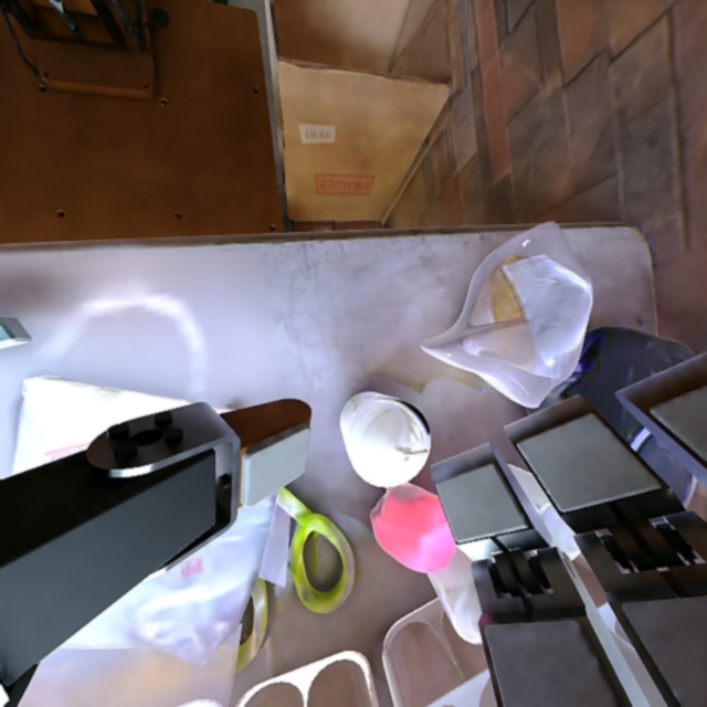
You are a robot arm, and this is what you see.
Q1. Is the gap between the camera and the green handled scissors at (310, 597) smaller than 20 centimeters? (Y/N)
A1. Y.

